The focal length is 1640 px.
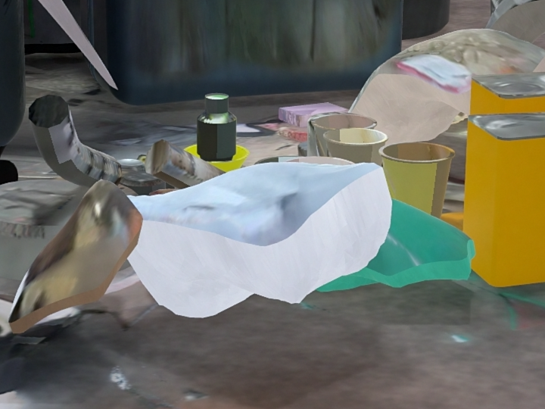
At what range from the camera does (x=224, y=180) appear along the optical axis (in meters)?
1.611

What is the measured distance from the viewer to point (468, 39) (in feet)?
7.159

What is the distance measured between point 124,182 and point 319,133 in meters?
0.251

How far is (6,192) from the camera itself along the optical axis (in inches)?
73.21

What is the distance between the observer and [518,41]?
86.65 inches

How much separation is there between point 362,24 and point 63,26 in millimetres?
992

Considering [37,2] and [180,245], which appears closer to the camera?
[180,245]

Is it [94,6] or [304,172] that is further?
[94,6]

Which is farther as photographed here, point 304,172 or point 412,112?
point 412,112

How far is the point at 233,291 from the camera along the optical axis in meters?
1.642

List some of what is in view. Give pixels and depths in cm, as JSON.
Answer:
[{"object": "white plastic bag", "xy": [187, 230], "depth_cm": 152.7}, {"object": "small dark bottle", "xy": [220, 142], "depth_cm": 215.0}, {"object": "shiny brown curved scrap", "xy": [94, 229], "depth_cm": 152.9}]

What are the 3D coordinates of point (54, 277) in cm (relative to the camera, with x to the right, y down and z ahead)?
(-19.8, 6.6, 148.6)

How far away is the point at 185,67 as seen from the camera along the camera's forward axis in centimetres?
247.6

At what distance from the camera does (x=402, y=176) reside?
187.3 centimetres

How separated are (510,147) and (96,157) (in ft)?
1.507

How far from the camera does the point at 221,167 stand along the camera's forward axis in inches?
84.62

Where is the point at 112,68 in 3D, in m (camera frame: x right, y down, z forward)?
(-0.242, -0.205, 2.467)

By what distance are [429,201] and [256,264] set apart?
1.513ft
